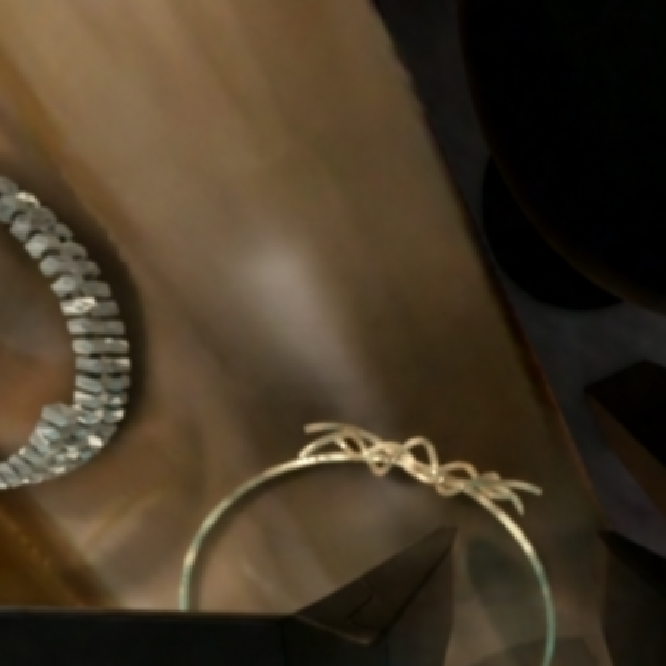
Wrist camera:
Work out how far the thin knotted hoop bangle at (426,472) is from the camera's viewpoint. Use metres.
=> About 0.098 m from the camera.
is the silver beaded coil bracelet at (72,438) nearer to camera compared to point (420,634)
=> No.
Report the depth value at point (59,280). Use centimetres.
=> I'd estimate 11.4 cm.
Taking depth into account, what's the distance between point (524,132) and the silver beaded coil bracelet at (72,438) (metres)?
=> About 0.292 m apart.
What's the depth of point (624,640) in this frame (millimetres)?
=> Its depth is about 63 mm.
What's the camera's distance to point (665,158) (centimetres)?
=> It's 28.2 cm away.
